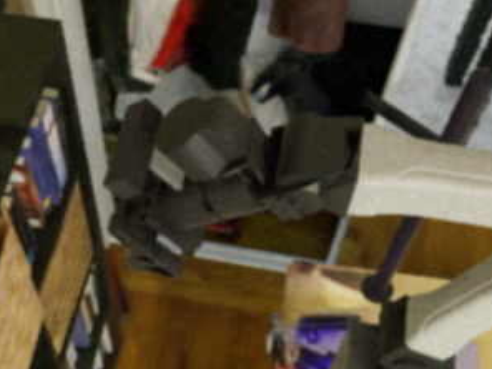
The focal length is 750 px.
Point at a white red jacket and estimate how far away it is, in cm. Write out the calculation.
Pixel: (180, 44)
Edges: (133, 24), (200, 30)
Apparent size = √((200 − 133)² + (30 − 24)²) = 67 px
Actual size ≈ 17.4 cm
Distance from the camera = focal length × actual size / apparent size = 750 × 17.4 / 67 = 194.8 cm
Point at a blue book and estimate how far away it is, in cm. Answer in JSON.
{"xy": [39, 127], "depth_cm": 135.9}
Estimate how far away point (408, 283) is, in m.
1.62
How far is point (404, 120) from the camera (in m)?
1.43
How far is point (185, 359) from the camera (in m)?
2.56
